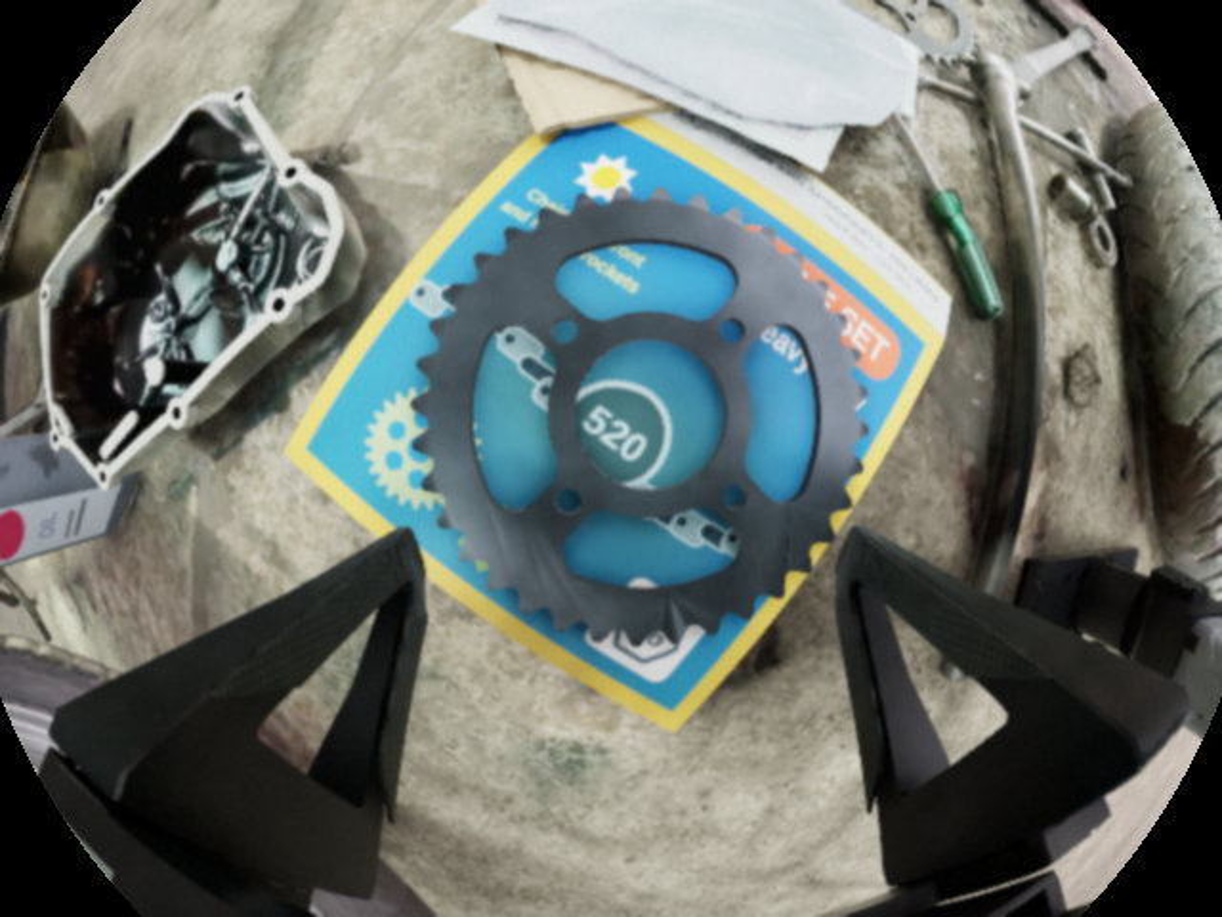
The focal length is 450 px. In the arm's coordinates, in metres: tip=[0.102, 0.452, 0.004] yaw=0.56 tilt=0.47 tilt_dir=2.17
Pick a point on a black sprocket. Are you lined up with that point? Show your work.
Black sprocket: at (760, 287)
Going straight down, the gripper lands at: (626, 491)
Offset right in the picture ≈ 0.055 m
Offset up in the picture ≈ 0.081 m
Picture right, in the arm's axes = (cos(yaw), sin(yaw)) = (cos(0.56), sin(0.56)) = (0.847, 0.531)
Picture up, in the arm's axes = (-sin(yaw), cos(yaw)) = (-0.531, 0.847)
Move = offset right · picture right + offset up · picture up = 0.055 · (0.847, 0.531) + 0.081 · (-0.531, 0.847) = (0.004, 0.098) m
Target = tip + move = (0.102, 0.452) + (0.004, 0.098) = (0.106, 0.550) m
Length of the move = √(0.004² + 0.098²) = 0.098 m
Lined up (within 0.02 m)? 0.098 ≥ 0.02, so no
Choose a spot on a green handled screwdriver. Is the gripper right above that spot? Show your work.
Green handled screwdriver: at (982, 289)
Going straight down, the gripper lands at: (626, 491)
Offset right in the picture ≈ 0.217 m
Offset up in the picture ≈ 0.111 m
Picture right, in the arm's axes = (cos(yaw), sin(yaw)) = (cos(0.56), sin(0.56)) = (0.847, 0.531)
Picture up, in the arm's axes = (-sin(yaw), cos(yaw)) = (-0.531, 0.847)
Move = offset right · picture right + offset up · picture up = 0.217 · (0.847, 0.531) + 0.111 · (-0.531, 0.847) = (0.125, 0.209) m
Target = tip + move = (0.102, 0.452) + (0.125, 0.209) = (0.227, 0.661) m
Length of the move = √(0.125² + 0.209²) = 0.244 m
Lined up (within 0.02 m)? 0.244 ≥ 0.02, so no
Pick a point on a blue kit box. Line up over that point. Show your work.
Blue kit box: at (907, 339)
Going straight down, the gripper lands at: (626, 491)
Offset right in the picture ≈ 0.134 m
Offset up in the picture ≈ 0.068 m
Picture right, in the arm's axes = (cos(yaw), sin(yaw)) = (cos(0.56), sin(0.56)) = (0.847, 0.531)
Picture up, in the arm's axes = (-sin(yaw), cos(yaw)) = (-0.531, 0.847)
Move = offset right · picture right + offset up · picture up = 0.134 · (0.847, 0.531) + 0.068 · (-0.531, 0.847) = (0.077, 0.129) m
Target = tip + move = (0.102, 0.452) + (0.077, 0.129) = (0.179, 0.581) m
Length of the move = √(0.077² + 0.129²) = 0.150 m
Lined up before moving (within 0.02 m)? 0.150 ≥ 0.02, so no
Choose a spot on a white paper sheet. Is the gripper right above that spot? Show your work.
White paper sheet: at (810, 144)
Going straight down, the gripper lands at: (626, 491)
Offset right in the picture ≈ 0.086 m
Offset up in the picture ≈ 0.158 m
Picture right, in the arm's axes = (cos(yaw), sin(yaw)) = (cos(0.56), sin(0.56)) = (0.847, 0.531)
Picture up, in the arm's axes = (-sin(yaw), cos(yaw)) = (-0.531, 0.847)
Move = offset right · picture right + offset up · picture up = 0.086 · (0.847, 0.531) + 0.158 · (-0.531, 0.847) = (-0.011, 0.179) m
Target = tip + move = (0.102, 0.452) + (-0.011, 0.179) = (0.091, 0.631) m
Length of the move = √((-0.011)² + 0.179²) = 0.179 m
Lined up (within 0.02 m)? 0.179 ≥ 0.02, so no
